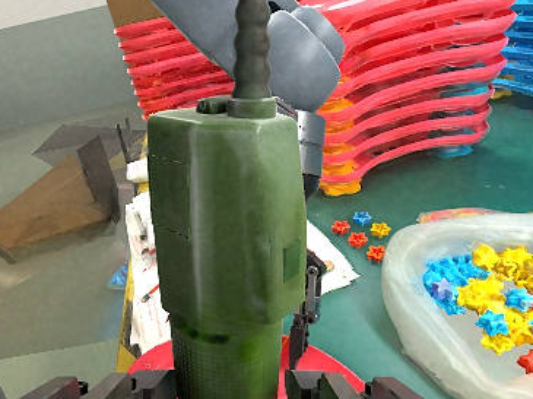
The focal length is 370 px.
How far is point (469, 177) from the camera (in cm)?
62.9
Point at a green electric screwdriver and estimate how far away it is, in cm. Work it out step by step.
Position in the image: (254, 221)
Endpoints: (149, 181), (302, 167)
Size in pixels = √((302 - 149)² + (181 - 167)²) = 154 px
True size ≈ 4.5 cm
Depth = focal length · true size / size in pixels = 370 · 4.5 / 154 = 10.8 cm
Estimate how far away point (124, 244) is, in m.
1.975
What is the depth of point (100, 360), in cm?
136.1
